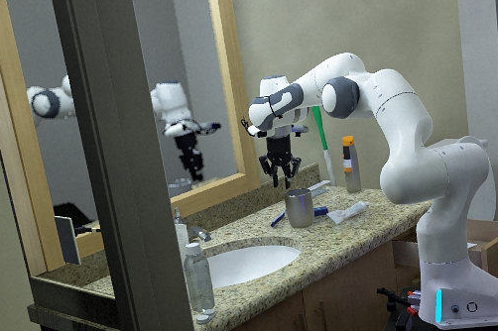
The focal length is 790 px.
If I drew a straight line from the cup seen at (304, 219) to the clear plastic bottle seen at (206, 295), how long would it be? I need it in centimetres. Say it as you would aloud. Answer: sixty-one centimetres
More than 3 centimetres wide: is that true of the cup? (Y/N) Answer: Y
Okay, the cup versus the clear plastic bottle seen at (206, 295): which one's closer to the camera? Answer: the clear plastic bottle
